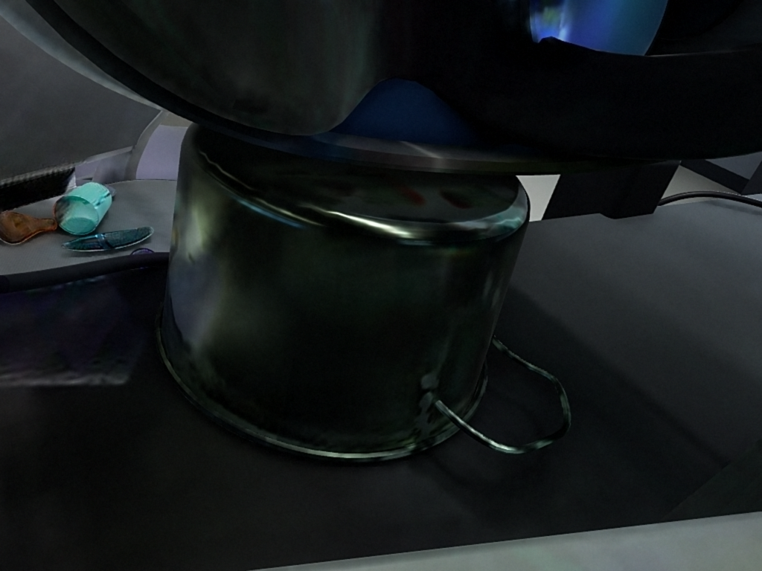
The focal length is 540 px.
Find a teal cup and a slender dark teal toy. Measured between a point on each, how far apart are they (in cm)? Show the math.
Teal cup: pixel (91, 201), depth ≈ 61.9 cm
Slender dark teal toy: pixel (105, 238), depth ≈ 60.5 cm
Gap across the image ≈ 4.9 cm
Depth gap = 61.9 - 60.5 = 1.4 cm
Distance = √(gap across the image² + depth gap²) = √(4.9² + 1.4²) = 5.1 cm
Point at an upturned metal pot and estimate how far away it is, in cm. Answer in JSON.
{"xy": [303, 249], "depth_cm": 9.9}
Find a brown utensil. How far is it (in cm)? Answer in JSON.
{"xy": [13, 224], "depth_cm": 58.6}
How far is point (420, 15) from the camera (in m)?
0.113
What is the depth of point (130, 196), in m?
0.745
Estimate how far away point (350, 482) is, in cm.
11.9
